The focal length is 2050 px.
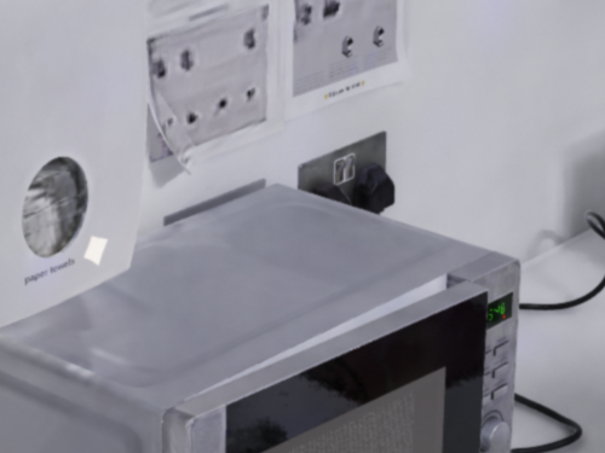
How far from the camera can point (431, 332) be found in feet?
5.701

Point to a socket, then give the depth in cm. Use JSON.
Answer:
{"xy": [322, 166], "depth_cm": 210.8}

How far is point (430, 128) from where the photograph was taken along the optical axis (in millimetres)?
2251

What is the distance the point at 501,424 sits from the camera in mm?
1874

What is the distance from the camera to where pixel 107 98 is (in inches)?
64.59

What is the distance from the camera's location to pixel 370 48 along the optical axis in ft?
6.977

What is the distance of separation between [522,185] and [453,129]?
18.3 centimetres

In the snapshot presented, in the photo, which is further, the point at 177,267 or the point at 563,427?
the point at 563,427

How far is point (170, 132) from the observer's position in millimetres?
1903

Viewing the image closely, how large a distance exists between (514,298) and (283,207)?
245 millimetres

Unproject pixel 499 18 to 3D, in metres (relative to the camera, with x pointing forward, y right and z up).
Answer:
(2.305, 0.222, 0.235)

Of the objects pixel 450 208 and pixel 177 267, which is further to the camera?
pixel 450 208

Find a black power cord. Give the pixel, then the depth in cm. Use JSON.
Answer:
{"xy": [603, 284], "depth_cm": 233.7}

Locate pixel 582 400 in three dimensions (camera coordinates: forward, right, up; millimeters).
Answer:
(2149, 293, -182)

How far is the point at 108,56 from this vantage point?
5.347 ft

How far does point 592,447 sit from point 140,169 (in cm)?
60.8

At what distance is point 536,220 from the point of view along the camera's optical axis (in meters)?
2.481

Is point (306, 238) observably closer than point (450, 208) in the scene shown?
Yes

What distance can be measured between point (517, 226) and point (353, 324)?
0.761 meters
